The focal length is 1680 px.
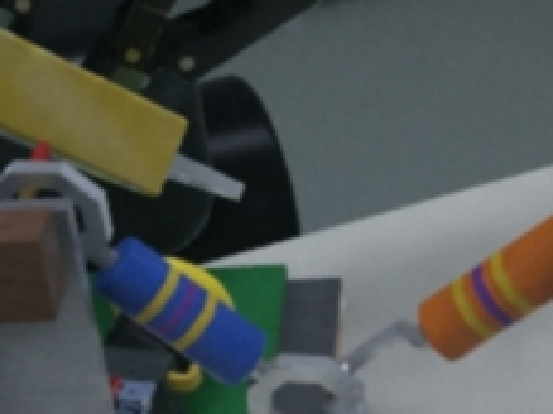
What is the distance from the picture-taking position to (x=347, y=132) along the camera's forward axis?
7.414 feet

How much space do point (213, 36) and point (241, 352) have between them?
0.18m

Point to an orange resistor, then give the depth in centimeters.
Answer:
(483, 291), 40.1 centimeters

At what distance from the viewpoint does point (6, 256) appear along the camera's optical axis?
0.37 metres

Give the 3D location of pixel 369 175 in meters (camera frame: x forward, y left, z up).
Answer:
(2.159, -0.120, 0.041)

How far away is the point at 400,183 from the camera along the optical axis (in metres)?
2.14

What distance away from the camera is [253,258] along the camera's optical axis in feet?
2.37

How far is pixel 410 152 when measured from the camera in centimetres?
219.6

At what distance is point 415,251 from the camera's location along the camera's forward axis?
28.10 inches

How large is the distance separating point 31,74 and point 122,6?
85 mm

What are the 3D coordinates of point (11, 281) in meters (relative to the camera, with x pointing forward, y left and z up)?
(0.374, 0.059, -0.017)

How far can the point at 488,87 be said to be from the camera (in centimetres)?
232.2

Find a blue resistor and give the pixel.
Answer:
(172, 299)

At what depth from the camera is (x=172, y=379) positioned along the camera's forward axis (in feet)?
1.62

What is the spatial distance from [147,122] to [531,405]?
18.4cm

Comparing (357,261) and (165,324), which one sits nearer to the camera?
(165,324)

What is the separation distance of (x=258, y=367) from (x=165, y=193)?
38.5 cm
